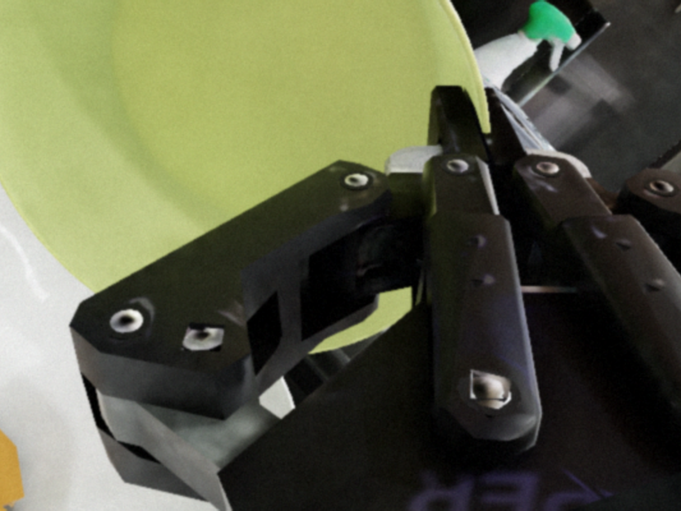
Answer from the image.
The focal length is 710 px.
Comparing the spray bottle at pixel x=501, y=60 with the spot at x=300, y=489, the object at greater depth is the spray bottle at pixel x=501, y=60.
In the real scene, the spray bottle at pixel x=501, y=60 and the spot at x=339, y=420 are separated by 94 cm, point to point.
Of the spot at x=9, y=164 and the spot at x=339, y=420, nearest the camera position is the spot at x=339, y=420.
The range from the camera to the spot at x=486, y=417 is 7 cm.
